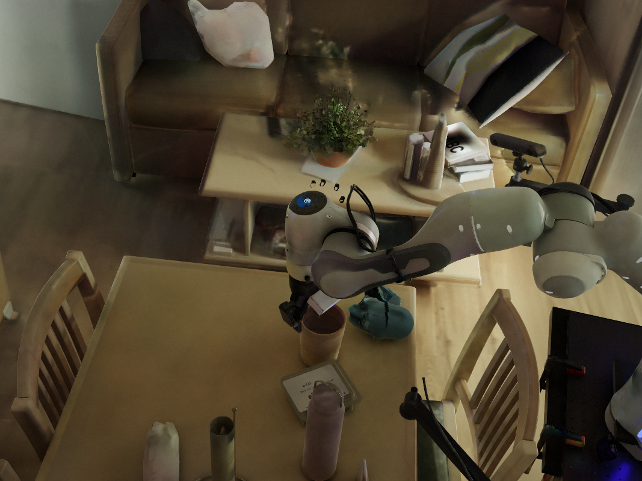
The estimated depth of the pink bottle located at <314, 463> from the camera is 1.59 m.
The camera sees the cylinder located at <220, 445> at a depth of 1.39 m.
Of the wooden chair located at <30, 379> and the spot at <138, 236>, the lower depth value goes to the wooden chair located at <30, 379>.
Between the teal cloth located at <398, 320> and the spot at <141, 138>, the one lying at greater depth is the spot at <141, 138>.
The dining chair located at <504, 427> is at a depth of 1.80 m.
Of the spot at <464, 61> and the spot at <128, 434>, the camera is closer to the spot at <128, 434>.
